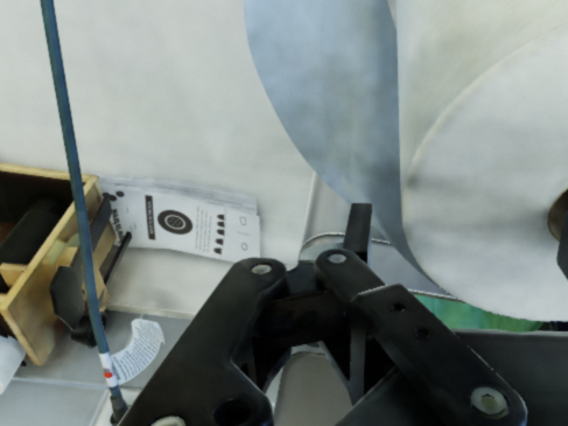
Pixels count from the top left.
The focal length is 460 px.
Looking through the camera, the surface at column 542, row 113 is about 0.121 m away.
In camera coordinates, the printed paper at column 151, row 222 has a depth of 0.677 m.
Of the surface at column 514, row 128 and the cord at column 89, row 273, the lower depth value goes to the surface at column 514, row 128.
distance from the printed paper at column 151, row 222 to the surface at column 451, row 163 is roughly 0.581 m
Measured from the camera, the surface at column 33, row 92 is 0.568 m away.
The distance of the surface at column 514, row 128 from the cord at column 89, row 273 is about 0.423 m.
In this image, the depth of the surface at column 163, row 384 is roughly 0.085 m.
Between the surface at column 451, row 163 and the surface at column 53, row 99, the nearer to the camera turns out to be the surface at column 451, row 163.
